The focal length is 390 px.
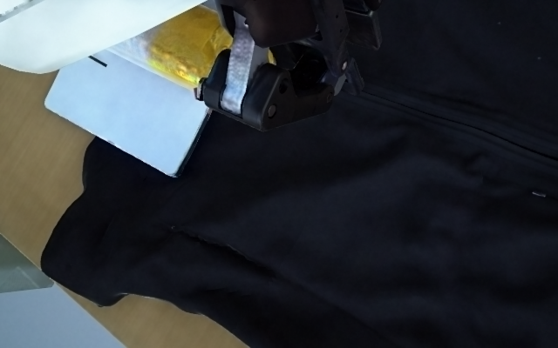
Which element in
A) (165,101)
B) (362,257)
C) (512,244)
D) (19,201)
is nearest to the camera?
(512,244)

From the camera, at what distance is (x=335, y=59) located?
6.71 inches

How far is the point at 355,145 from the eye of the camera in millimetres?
313

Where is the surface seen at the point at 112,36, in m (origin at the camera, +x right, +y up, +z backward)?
(-0.015, 0.013, -0.036)

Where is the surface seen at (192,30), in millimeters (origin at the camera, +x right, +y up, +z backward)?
(-67, 110, -302)

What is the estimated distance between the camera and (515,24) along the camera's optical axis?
29.3cm

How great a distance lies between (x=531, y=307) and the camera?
245 mm

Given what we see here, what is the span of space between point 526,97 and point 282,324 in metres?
0.242

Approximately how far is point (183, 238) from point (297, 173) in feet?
0.352

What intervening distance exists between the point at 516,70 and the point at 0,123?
52.5 centimetres

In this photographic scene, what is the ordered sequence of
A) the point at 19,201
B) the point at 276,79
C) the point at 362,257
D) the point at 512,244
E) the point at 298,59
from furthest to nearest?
the point at 19,201
the point at 362,257
the point at 512,244
the point at 298,59
the point at 276,79

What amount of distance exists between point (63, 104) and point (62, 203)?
10.5 centimetres

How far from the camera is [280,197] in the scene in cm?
30.6

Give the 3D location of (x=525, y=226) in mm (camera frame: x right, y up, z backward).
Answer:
(161, -34, -257)

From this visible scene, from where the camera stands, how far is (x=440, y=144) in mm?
293

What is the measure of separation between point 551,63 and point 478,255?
0.491ft

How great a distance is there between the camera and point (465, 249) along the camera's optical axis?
27.4cm

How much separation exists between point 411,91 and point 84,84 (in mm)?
327

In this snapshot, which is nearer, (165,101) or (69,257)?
(69,257)

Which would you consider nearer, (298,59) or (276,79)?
(276,79)

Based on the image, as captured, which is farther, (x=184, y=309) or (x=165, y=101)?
(x=165, y=101)

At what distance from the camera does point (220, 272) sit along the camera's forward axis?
308 millimetres

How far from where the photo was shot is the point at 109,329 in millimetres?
363
